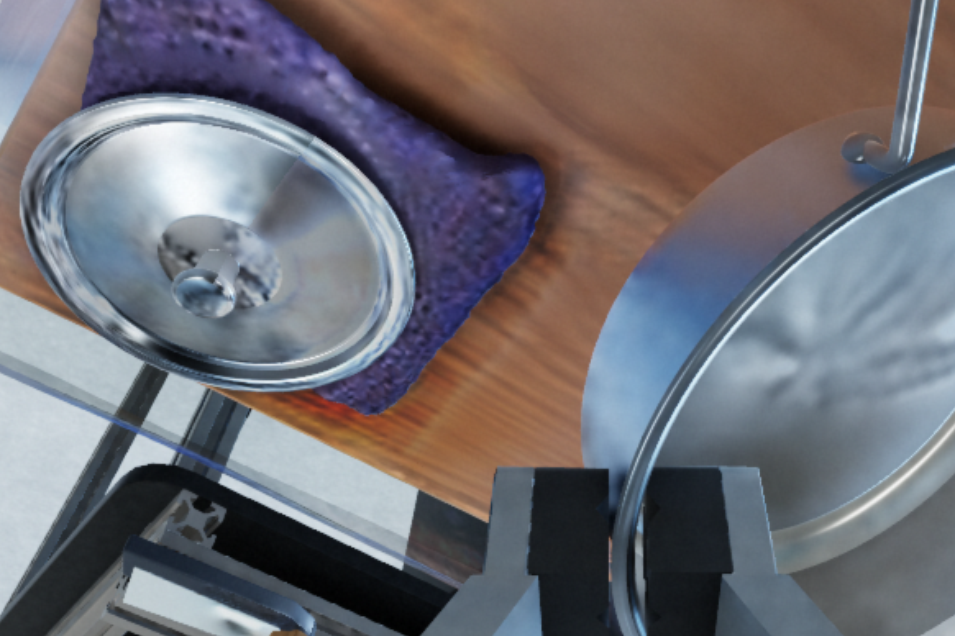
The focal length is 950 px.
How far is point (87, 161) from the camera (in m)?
0.229
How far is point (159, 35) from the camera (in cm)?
21.2
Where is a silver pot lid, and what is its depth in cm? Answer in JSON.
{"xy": [268, 299], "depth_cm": 24.9}
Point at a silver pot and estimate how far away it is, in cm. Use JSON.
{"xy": [929, 261], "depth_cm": 15.8}
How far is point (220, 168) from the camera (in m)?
0.227
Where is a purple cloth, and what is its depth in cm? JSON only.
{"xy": [212, 33], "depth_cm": 21.1}
